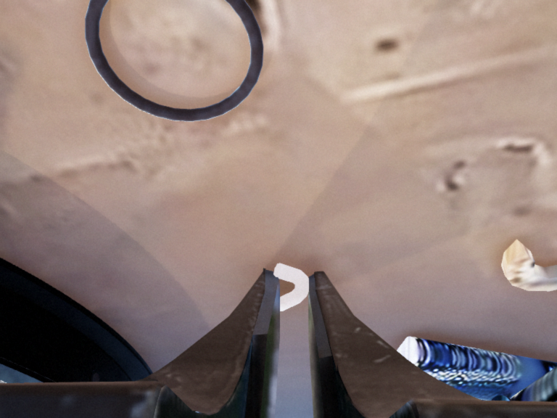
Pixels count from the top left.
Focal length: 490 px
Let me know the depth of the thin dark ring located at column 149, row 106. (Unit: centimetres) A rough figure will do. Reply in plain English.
About 9 cm.
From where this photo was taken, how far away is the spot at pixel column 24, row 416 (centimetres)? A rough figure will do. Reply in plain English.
I'd say 3 cm.
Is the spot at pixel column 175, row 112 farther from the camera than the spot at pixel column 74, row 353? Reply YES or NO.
NO
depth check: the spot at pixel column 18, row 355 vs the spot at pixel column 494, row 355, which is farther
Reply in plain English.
The spot at pixel column 494, row 355 is more distant.
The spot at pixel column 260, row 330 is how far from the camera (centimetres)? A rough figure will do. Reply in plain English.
Its depth is about 9 cm.
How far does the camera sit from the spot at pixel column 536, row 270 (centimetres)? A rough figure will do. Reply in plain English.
It's about 14 cm away.
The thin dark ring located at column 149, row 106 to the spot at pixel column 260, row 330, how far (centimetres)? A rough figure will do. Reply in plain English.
Somewhere around 5 cm.
